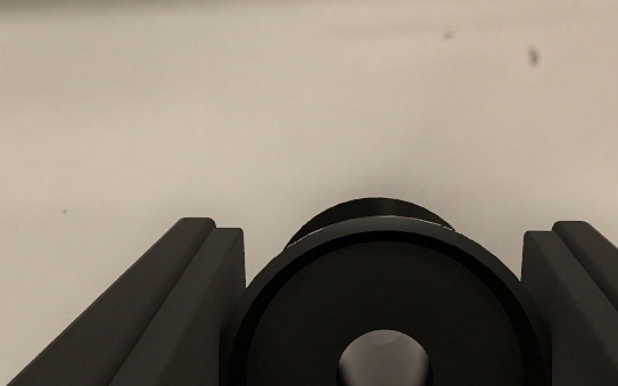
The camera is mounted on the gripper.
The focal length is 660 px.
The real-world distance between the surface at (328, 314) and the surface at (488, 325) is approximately fifteen millimetres.
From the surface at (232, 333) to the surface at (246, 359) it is four millimetres.
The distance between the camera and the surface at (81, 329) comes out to forty-nine millimetres.
